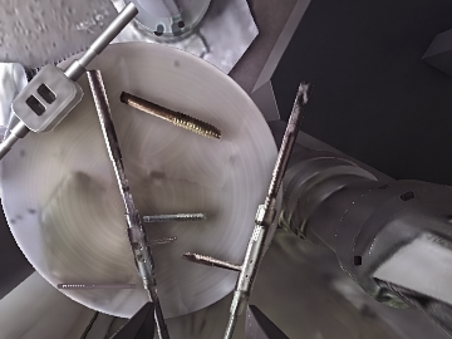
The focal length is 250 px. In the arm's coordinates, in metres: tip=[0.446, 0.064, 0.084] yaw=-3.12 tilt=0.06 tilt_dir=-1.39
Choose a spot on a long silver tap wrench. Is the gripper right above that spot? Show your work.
Long silver tap wrench: at (268, 221)
Where the gripper would land: (200, 223)
Error right in the image ≈ 0.051 m
Error up in the image ≈ 0.009 m
Image right, in the arm's axes = (cos(yaw), sin(yaw)) = (cos(-3.12), sin(-3.12)) = (-1.000, -0.022)
Image up, in the arm's axes = (-sin(yaw), cos(yaw)) = (0.022, -1.000)
Move = error right · image right + error up · image up = 0.051 · (-1.000, -0.022) + 0.009 · (0.022, -1.000) = (-0.051, -0.010) m
Target = tip + move = (0.446, 0.064) + (-0.051, -0.010) = (0.395, 0.054) m
Length of the move = √((-0.051)² + (-0.010)²) = 0.052 m
Lined up (within 0.02 m)? 0.052 ≥ 0.02, so no
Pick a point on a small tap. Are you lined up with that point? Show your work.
Small tap: at (157, 109)
Where the gripper would land: (200, 223)
Error right in the image ≈ -0.033 m
Error up in the image ≈ 0.089 m
Image right, in the arm's axes = (cos(yaw), sin(yaw)) = (cos(-3.12), sin(-3.12)) = (-1.000, -0.022)
Image up, in the arm's axes = (-sin(yaw), cos(yaw)) = (0.022, -1.000)
Move = error right · image right + error up · image up = -0.033 · (-1.000, -0.022) + 0.089 · (0.022, -1.000) = (0.035, -0.088) m
Target = tip + move = (0.446, 0.064) + (0.035, -0.088) = (0.481, -0.024) m
Length of the move = √(0.035² + (-0.088)²) = 0.095 m
Lined up (within 0.02 m)? 0.095 ≥ 0.02, so no
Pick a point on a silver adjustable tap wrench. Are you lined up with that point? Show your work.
Silver adjustable tap wrench: at (48, 75)
Where the gripper would land: (200, 223)
Error right in the image ≈ -0.106 m
Error up in the image ≈ 0.108 m
Image right, in the arm's axes = (cos(yaw), sin(yaw)) = (cos(-3.12), sin(-3.12)) = (-1.000, -0.022)
Image up, in the arm's axes = (-sin(yaw), cos(yaw)) = (0.022, -1.000)
Move = error right · image right + error up · image up = -0.106 · (-1.000, -0.022) + 0.108 · (0.022, -1.000) = (0.108, -0.106) m
Target = tip + move = (0.446, 0.064) + (0.108, -0.106) = (0.554, -0.042) m
Length of the move = √(0.108² + (-0.106)²) = 0.151 m
Lined up (within 0.02 m)? 0.151 ≥ 0.02, so no
